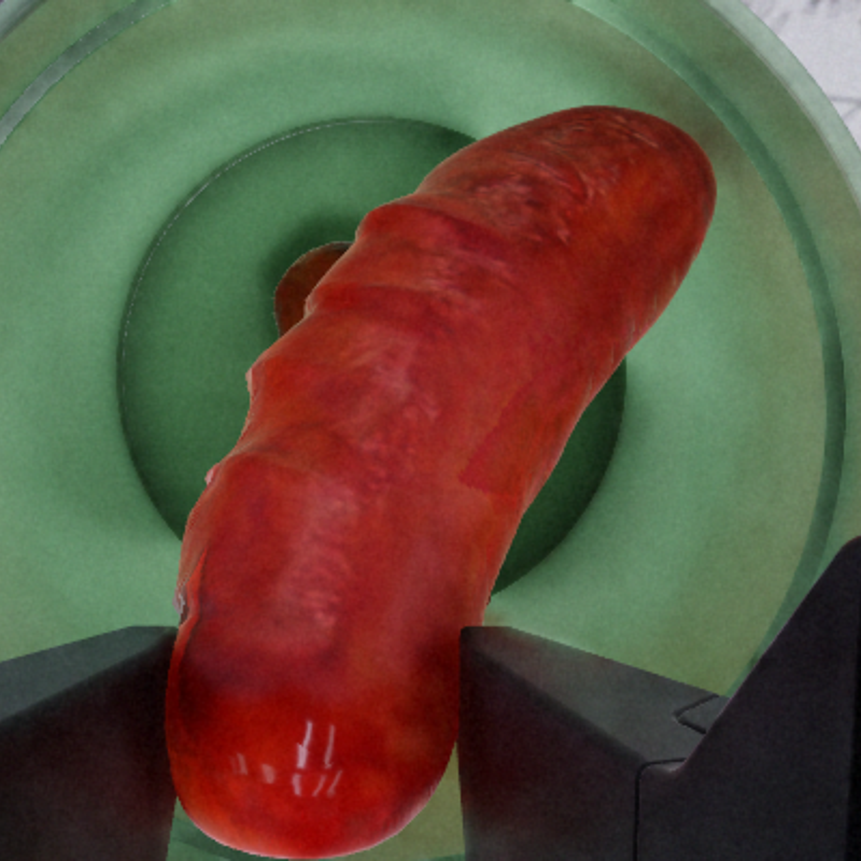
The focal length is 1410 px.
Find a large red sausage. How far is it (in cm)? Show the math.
Position in the image: (519, 248)
Endpoints: (247, 385), (520, 519)
Apparent size = √((520 - 247)² + (519 - 385)²) = 304 px
Physical size ≈ 2.8 cm
Depth = focal length × physical size / apparent size = 1410 × 2.8 / 304 = 13.0 cm
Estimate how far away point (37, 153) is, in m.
0.161
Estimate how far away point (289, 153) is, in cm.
27.6
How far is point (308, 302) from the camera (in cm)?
13.6
